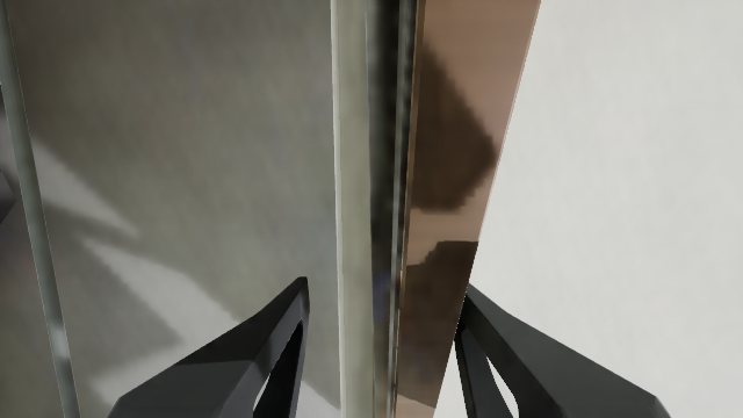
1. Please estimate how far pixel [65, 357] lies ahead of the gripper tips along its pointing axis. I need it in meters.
0.192 m
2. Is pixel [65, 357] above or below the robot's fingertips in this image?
Below
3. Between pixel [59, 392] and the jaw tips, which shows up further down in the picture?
Pixel [59, 392]
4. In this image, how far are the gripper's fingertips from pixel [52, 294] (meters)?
0.422 m
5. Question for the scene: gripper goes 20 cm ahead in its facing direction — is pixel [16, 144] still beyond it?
Yes
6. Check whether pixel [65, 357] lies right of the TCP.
No
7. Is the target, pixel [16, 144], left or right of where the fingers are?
Left
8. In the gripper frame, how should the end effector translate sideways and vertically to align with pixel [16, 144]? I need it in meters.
0.323 m left / 0.040 m down
